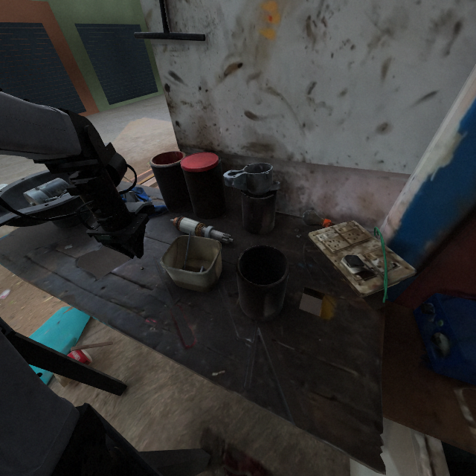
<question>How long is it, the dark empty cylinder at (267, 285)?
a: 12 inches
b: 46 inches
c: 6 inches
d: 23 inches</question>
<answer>c</answer>
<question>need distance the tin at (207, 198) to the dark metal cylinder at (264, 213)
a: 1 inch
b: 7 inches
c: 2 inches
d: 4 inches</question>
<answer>b</answer>
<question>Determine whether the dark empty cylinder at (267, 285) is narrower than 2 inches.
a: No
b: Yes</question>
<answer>a</answer>
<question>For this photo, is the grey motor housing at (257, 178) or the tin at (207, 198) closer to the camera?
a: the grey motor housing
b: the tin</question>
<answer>a</answer>
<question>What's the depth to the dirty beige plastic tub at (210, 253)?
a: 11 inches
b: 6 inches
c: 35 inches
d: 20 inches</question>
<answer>d</answer>
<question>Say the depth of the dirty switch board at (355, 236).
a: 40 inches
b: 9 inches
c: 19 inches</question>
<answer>c</answer>
